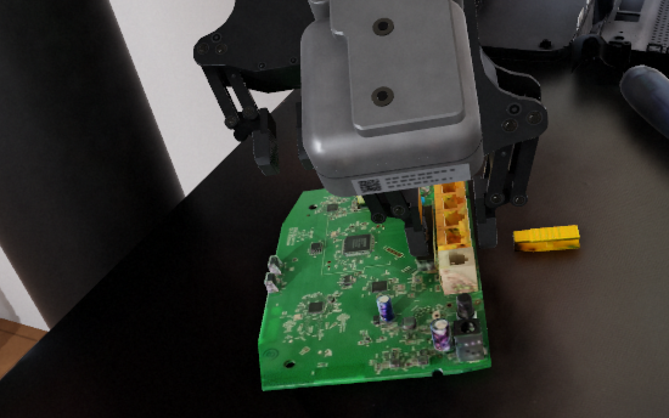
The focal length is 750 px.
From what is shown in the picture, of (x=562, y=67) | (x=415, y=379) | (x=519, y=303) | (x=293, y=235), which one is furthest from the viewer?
(x=562, y=67)

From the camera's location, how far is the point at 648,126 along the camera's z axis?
1.409 feet

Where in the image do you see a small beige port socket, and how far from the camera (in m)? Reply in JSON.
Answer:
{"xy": [465, 281], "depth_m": 0.340}

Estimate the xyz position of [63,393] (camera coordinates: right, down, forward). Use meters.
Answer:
(-0.127, 0.086, 0.352)

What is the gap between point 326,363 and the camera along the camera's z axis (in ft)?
1.071

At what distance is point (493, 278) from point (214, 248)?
158 millimetres

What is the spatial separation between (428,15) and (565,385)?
0.180 m

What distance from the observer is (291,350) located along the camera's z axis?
0.338 meters

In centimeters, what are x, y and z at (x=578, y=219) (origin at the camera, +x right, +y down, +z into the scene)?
(12.3, 0.5, 37.6)

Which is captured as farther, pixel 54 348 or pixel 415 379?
pixel 54 348

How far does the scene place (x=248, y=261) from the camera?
1.327 ft

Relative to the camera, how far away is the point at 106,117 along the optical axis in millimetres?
457

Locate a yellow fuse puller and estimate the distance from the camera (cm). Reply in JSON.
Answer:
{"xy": [521, 241], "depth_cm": 36.1}

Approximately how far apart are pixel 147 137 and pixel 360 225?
0.173 metres

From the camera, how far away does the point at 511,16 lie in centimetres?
57.3

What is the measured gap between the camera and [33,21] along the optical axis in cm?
40.9

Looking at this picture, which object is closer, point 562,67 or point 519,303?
point 519,303

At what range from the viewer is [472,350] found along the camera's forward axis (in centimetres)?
30.7

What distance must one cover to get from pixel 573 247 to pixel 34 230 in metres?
0.323
